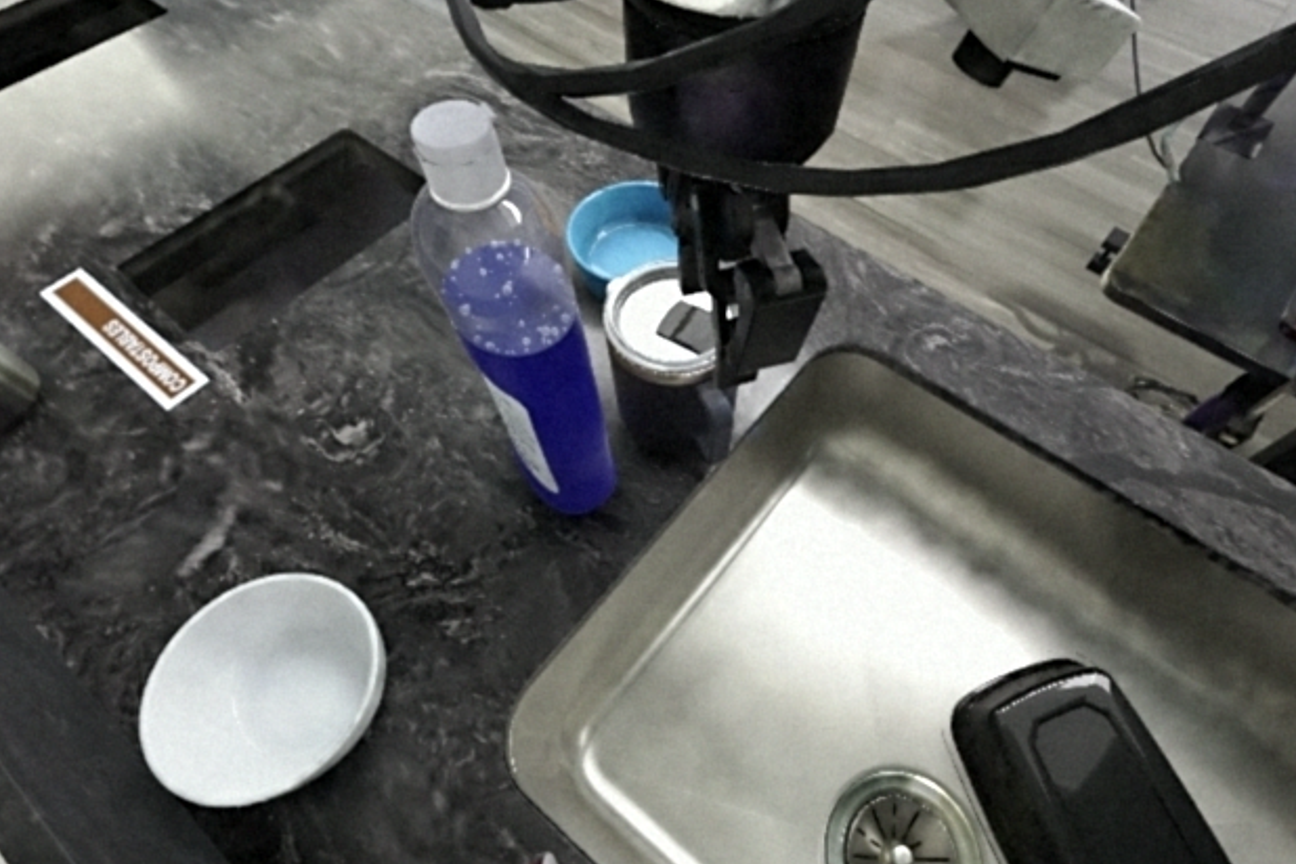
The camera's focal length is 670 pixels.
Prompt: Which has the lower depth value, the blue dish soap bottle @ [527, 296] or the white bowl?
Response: the blue dish soap bottle

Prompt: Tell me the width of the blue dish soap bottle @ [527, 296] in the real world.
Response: 58 mm

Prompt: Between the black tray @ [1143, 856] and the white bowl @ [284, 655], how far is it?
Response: 576 mm

